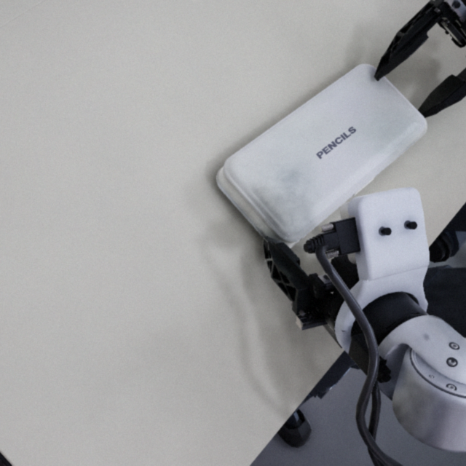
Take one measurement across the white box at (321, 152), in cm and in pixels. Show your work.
Actual size ≈ 8.9 cm
Endpoints: (289, 114), (356, 194)
Size in pixels = √((356 - 289)² + (194 - 114)²) = 104 px
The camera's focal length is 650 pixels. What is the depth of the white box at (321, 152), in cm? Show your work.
Distance = focal length × actual size / size in pixels = 650 × 8.9 / 104 = 55.6 cm
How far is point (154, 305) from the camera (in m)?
0.497
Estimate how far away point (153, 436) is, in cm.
46.0
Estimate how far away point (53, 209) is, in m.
0.508
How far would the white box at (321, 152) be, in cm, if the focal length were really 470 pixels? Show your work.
Distance = focal length × actual size / size in pixels = 470 × 8.9 / 104 = 40.2 cm
